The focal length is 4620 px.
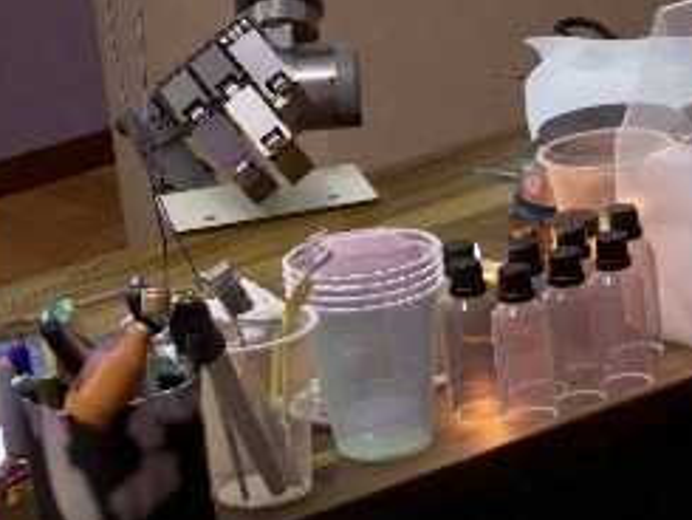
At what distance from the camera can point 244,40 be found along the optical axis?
11.313 feet

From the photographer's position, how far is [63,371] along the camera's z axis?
279.8 cm

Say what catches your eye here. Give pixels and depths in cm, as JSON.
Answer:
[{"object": "pen holder", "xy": [148, 507], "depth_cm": 274.8}, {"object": "clear bottle", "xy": [574, 332], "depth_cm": 292.2}]

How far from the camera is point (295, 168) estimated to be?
3401 millimetres

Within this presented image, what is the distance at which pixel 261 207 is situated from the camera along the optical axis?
344.4 cm

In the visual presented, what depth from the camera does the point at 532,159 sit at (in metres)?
3.254

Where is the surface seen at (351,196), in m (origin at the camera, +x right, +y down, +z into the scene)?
(0.004, -0.047, 3.444)

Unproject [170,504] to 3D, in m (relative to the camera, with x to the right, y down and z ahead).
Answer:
(-0.104, 0.146, 2.757)

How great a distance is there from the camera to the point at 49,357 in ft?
9.177

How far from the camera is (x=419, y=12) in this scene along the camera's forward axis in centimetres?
504.8

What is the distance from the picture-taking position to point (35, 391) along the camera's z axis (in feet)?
9.031
